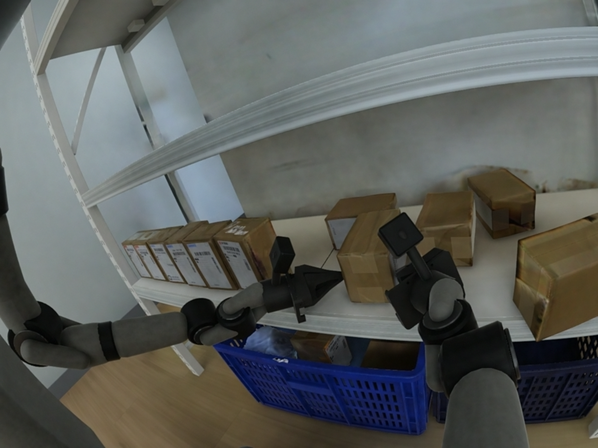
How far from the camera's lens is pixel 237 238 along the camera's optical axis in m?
0.55

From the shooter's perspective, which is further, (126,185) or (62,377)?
(62,377)

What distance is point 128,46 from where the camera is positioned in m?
0.86

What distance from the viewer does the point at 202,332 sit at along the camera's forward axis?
1.389 feet

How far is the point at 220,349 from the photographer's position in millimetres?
746

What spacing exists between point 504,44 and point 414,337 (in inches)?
16.46

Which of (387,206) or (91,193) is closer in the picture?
(387,206)

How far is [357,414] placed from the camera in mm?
670

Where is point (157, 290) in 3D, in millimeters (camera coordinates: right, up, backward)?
(-431, -201, -813)

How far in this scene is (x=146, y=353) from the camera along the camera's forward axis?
1332 millimetres

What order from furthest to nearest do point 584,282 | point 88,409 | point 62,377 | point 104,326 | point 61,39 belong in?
point 62,377 → point 88,409 → point 61,39 → point 104,326 → point 584,282

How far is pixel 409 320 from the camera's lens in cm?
35.4

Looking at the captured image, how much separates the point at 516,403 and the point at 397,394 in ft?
1.65

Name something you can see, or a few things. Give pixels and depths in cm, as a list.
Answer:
- brown box [141,251]: 82.4 cm
- blue plastic crate [415,394]: 51.8 cm

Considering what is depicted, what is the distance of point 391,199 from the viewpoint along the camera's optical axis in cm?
61.6

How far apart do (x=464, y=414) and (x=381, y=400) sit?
0.55m

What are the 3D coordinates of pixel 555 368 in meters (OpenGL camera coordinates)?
(0.499, -0.282, -0.371)

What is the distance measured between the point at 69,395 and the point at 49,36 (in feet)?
5.69
